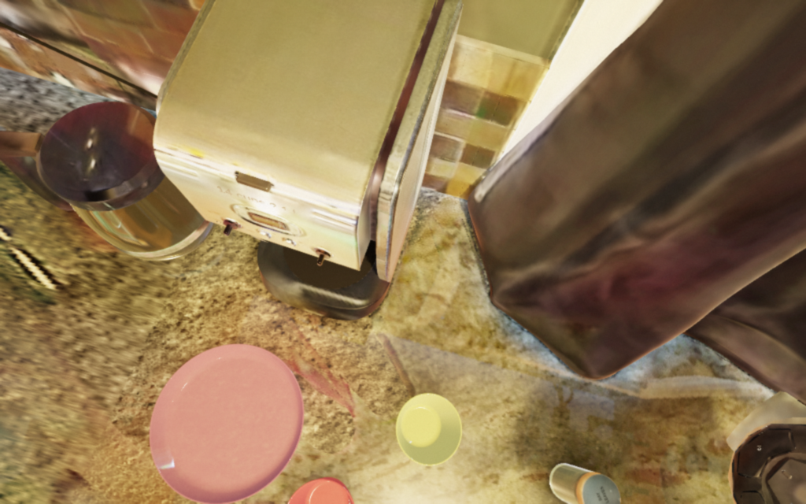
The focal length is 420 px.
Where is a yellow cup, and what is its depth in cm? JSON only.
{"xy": [431, 441], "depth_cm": 54.5}
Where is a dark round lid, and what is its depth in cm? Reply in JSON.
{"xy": [112, 160], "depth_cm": 44.9}
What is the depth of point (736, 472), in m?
0.231
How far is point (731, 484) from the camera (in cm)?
23.2
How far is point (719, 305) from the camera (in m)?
0.608
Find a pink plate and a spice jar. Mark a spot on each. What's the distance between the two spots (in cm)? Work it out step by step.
Pink plate: at (259, 404), depth ≈ 54.6 cm
Spice jar: at (567, 488), depth ≈ 49.2 cm
Difference across the image ≈ 39.1 cm
Depth difference = 54.6 − 49.2 = 5.4 cm
Straight-line distance = √(difference across the image² + depth difference²) = √(39.1² + 5.4²) = 39.5 cm
